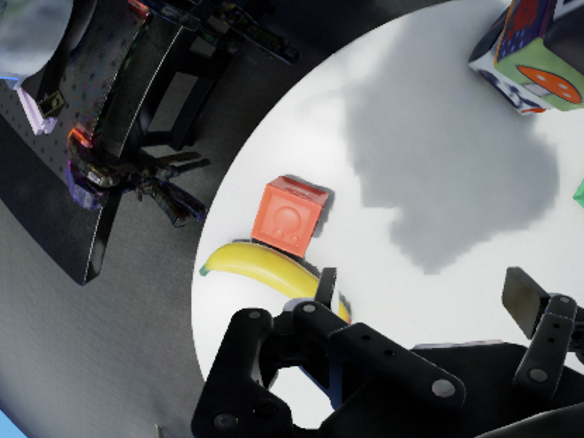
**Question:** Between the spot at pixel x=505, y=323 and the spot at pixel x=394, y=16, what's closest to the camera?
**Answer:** spot at pixel x=505, y=323

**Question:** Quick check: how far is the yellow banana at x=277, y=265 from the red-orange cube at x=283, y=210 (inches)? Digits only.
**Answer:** 3

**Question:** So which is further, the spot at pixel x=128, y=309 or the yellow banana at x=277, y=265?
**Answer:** spot at pixel x=128, y=309

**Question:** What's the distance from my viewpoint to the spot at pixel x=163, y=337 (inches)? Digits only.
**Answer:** 57

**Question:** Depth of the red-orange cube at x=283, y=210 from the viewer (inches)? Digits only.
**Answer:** 12

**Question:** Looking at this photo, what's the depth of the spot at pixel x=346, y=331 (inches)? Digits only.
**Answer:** 3

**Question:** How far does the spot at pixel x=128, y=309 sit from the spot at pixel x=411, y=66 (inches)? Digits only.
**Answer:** 63

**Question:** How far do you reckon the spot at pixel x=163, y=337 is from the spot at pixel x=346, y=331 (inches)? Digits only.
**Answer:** 63

